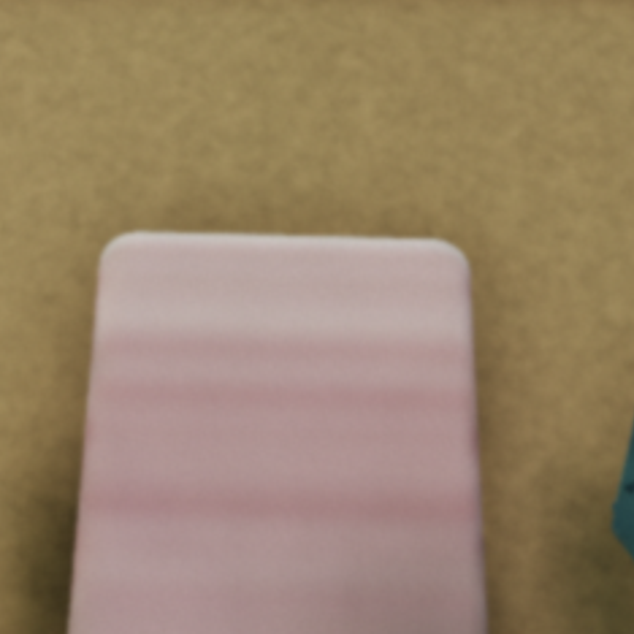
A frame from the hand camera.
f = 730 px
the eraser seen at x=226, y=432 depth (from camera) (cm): 9
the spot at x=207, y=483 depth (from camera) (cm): 9
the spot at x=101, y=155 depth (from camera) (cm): 14
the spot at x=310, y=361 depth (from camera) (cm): 10
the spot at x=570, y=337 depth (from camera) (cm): 13
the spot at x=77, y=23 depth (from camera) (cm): 15
